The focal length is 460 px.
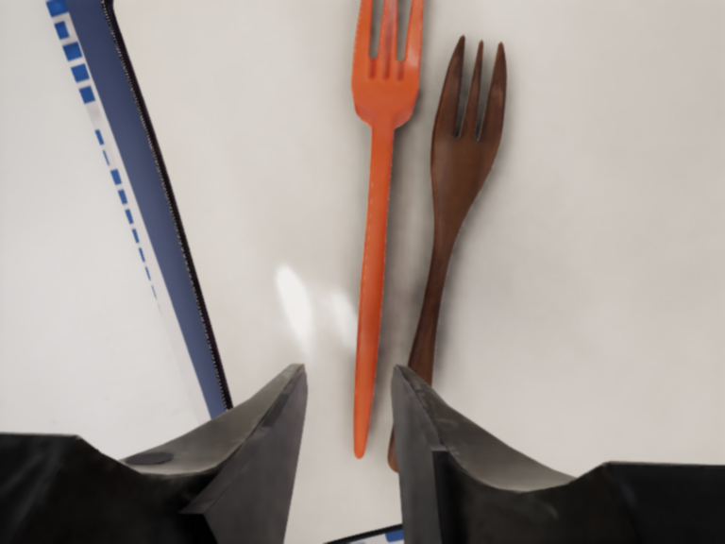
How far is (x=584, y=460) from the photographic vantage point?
0.606ft

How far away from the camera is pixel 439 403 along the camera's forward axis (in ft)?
0.350

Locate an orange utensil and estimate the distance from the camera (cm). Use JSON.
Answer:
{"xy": [385, 108], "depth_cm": 16.1}

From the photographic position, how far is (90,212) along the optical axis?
0.632ft

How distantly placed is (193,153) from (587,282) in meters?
0.154

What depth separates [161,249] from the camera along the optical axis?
0.191 meters

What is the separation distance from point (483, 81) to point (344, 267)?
0.276 feet

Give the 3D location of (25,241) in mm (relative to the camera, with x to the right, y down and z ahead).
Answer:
(-142, -13, 195)

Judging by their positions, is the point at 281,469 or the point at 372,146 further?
the point at 372,146

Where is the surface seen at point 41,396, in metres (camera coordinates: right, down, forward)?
(-0.144, 0.056, 0.208)

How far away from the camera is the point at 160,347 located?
202 millimetres

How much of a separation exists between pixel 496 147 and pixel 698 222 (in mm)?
82

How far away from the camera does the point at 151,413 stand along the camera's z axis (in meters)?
0.208

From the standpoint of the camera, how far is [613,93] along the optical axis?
0.537 feet

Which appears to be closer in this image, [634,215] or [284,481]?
[284,481]

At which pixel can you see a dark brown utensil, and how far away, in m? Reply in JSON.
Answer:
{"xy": [451, 188], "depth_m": 0.162}

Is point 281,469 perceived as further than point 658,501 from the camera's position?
Yes

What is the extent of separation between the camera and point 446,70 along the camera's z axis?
6.28 inches

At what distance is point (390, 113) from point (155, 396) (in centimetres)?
15.7
